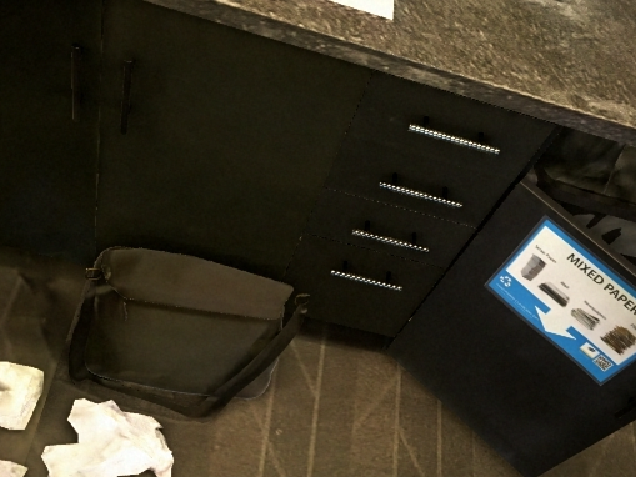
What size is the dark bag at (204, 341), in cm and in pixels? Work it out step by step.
Physical size ≈ 41.9 cm
Endpoints: (82, 305), (277, 363)
Size in pixels = √((277 − 82)² + (363 − 305)²) = 203 px
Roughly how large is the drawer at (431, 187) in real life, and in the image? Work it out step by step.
Physical size ≈ 30.3 cm
Endpoints: (333, 160), (493, 205)
Size in pixels = √((493 − 333)² + (205 − 160)²) = 166 px
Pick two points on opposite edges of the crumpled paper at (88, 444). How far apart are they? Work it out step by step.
Physical size ≈ 23.8 cm
Endpoints: (46, 446), (165, 441)
Size in pixels = √((165 − 46)² + (446 − 441)²) = 119 px
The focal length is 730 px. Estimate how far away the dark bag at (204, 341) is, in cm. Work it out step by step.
Distance from the camera = focal length × physical size ÷ size in pixels = 730 × 41.9 ÷ 203 = 150.7 cm
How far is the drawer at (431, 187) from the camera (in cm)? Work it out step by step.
Distance from the camera = focal length × physical size ÷ size in pixels = 730 × 30.3 ÷ 166 = 133.2 cm
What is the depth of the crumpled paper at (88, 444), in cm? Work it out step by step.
Distance from the camera = focal length × physical size ÷ size in pixels = 730 × 23.8 ÷ 119 = 146.0 cm
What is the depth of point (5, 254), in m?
1.687
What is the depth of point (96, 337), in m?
1.528
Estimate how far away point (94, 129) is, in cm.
125.4
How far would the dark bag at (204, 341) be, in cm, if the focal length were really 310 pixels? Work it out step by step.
Distance from the camera = focal length × physical size ÷ size in pixels = 310 × 41.9 ÷ 203 = 64.0 cm
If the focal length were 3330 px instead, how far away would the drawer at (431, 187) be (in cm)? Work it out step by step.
Distance from the camera = focal length × physical size ÷ size in pixels = 3330 × 30.3 ÷ 166 = 607.8 cm
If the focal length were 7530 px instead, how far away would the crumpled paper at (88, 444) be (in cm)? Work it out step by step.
Distance from the camera = focal length × physical size ÷ size in pixels = 7530 × 23.8 ÷ 119 = 1506.0 cm
